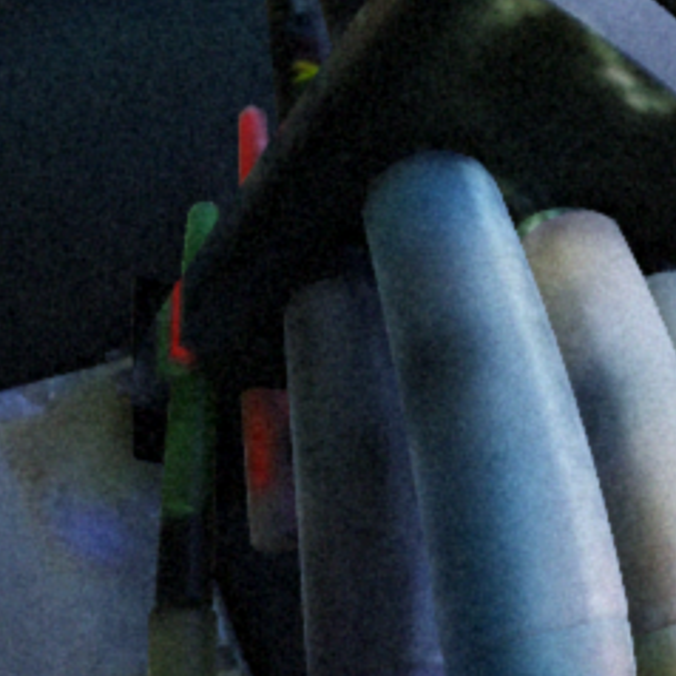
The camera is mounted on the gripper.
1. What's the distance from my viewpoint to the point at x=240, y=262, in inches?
3.1 in
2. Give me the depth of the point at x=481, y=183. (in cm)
5.2 cm
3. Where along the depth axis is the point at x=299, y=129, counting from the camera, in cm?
6.6 cm
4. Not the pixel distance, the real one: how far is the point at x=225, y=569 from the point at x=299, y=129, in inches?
5.1 in
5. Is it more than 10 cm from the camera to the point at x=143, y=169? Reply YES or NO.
YES
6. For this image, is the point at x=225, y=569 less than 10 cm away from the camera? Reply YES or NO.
NO
